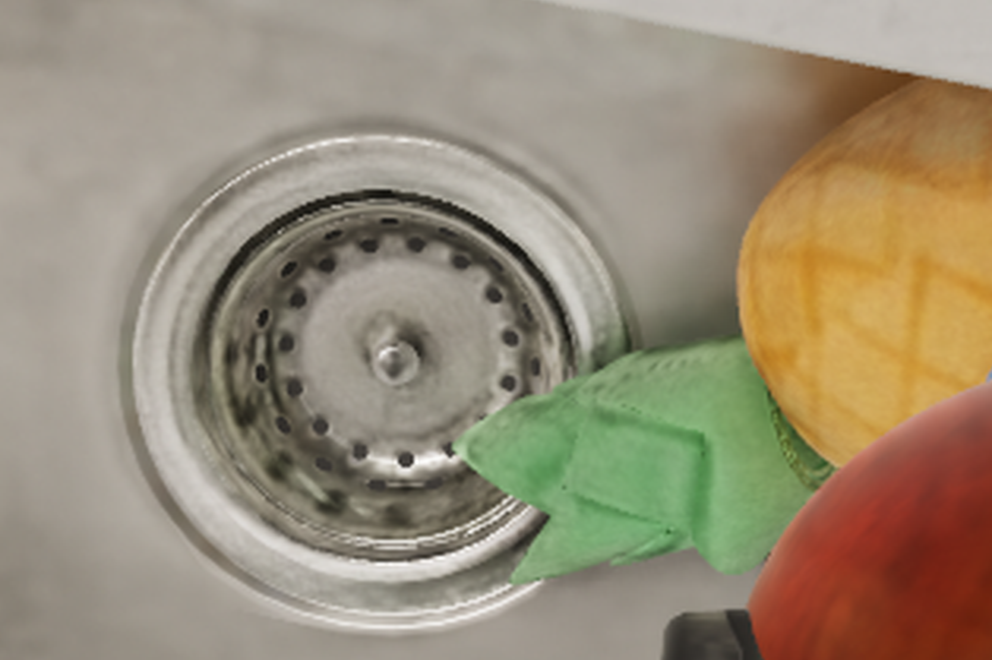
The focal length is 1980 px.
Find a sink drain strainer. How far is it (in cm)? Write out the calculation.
Location: (424, 292)
Endpoints: (307, 526), (452, 212)
Span in the image = sqrt((452 - 307)^2 + (526 - 212)^2) = 346 px
Actual span ≈ 8.2 cm
Depth = focal length * actual span / span in the image = 1980 * 8.2 / 346 = 46.9 cm
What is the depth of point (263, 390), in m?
0.465
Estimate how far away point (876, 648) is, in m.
0.138
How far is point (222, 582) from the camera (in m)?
0.450
